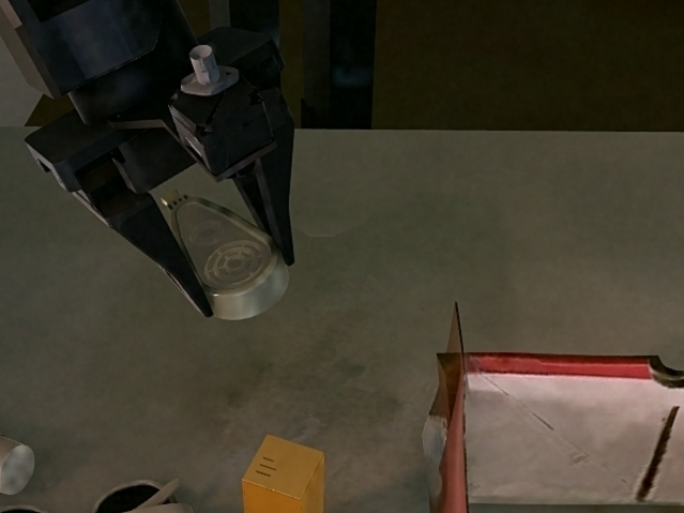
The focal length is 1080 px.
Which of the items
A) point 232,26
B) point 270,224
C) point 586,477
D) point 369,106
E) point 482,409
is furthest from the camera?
point 369,106

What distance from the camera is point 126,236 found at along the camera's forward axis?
1.392 feet

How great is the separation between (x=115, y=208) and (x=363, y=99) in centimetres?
66.3

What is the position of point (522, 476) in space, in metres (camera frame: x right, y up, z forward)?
(0.090, -0.110, 0.544)

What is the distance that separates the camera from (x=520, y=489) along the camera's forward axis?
551 millimetres

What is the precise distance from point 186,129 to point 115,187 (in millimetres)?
91

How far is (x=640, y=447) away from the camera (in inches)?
20.86

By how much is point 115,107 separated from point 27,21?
48 mm

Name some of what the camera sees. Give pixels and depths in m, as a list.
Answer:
- open cardboard box (512, 398): 0.507 m

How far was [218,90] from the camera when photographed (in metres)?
0.359

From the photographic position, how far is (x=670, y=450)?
0.532 meters

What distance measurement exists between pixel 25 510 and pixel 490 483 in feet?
0.786

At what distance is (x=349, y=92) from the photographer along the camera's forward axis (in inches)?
41.47

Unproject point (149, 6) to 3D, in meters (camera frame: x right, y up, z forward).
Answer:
(-0.072, 0.093, 0.403)

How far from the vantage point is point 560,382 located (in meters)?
0.499

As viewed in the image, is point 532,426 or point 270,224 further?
point 532,426

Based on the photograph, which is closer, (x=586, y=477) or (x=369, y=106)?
(x=586, y=477)

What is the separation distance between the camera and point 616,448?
20.88 inches
